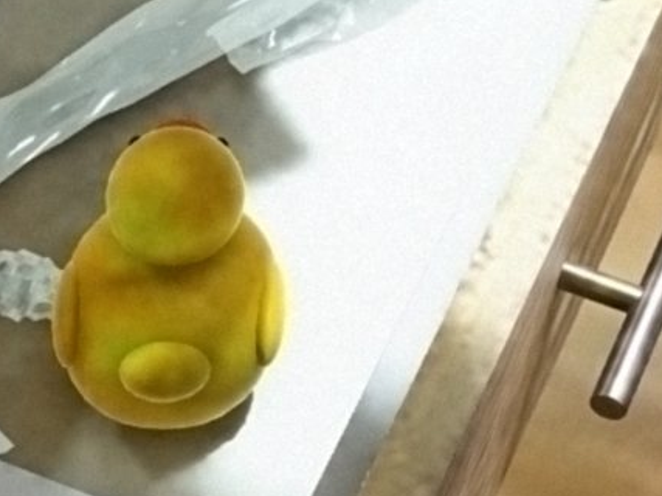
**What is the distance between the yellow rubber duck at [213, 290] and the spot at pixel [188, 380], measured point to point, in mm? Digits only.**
32

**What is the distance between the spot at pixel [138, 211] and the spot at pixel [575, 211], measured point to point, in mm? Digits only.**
120

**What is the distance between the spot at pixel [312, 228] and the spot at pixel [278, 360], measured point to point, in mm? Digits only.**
49

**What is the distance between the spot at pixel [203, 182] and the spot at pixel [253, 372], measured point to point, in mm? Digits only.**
56

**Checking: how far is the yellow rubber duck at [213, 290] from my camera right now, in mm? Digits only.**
726

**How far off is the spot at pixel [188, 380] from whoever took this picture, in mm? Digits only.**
705

